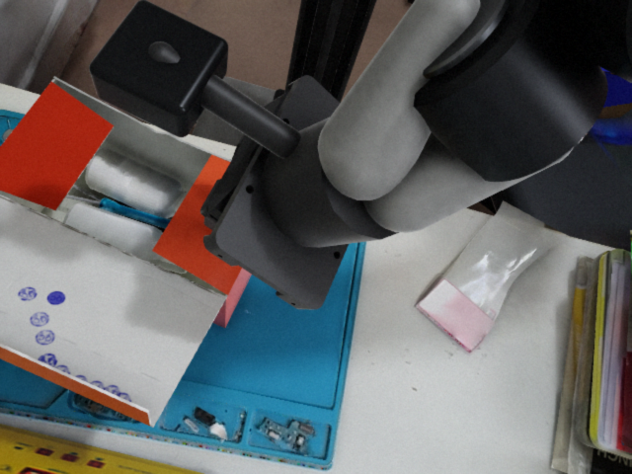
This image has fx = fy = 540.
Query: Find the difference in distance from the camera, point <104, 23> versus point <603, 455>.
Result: 39.7 in.
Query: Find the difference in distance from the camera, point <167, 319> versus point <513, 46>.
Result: 5.8 in.
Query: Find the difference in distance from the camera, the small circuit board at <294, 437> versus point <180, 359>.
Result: 4.1 in.
